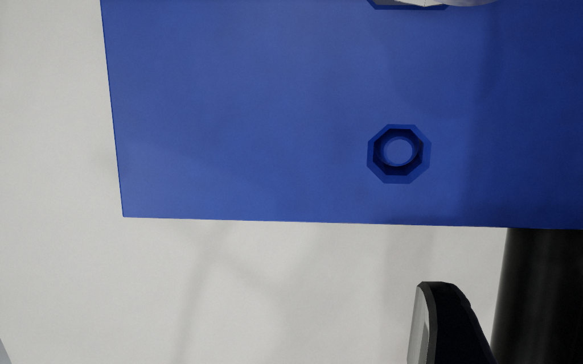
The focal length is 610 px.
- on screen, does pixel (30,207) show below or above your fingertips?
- above
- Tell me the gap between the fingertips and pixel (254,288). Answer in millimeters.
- 107mm
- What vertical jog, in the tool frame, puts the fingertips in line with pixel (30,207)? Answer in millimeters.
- down by 12mm
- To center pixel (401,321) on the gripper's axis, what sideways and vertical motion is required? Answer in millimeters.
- left by 4mm / down by 53mm
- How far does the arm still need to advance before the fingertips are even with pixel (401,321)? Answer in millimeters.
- 80mm
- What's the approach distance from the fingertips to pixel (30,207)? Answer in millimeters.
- 85mm
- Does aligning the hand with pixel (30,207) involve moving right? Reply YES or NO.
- NO
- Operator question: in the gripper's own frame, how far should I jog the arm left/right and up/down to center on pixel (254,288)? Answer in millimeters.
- left by 55mm / down by 41mm
